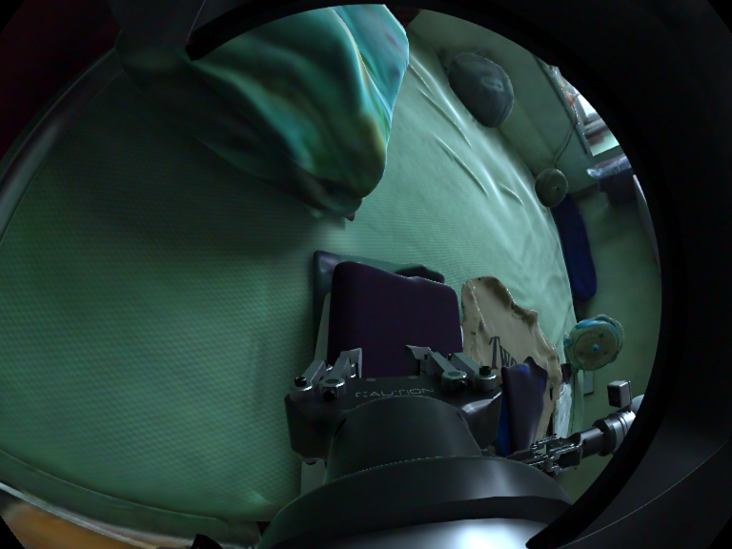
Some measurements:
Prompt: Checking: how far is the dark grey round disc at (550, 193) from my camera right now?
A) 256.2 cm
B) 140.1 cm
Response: B)

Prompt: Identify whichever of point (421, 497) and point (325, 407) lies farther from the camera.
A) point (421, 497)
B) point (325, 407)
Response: B)

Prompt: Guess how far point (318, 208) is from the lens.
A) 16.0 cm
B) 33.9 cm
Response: B)

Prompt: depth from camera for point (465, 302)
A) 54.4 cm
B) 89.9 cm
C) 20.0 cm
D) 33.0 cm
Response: A)

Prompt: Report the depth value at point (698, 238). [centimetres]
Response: 0.9 cm

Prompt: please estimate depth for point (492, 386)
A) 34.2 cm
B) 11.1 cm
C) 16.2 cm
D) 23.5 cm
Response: B)

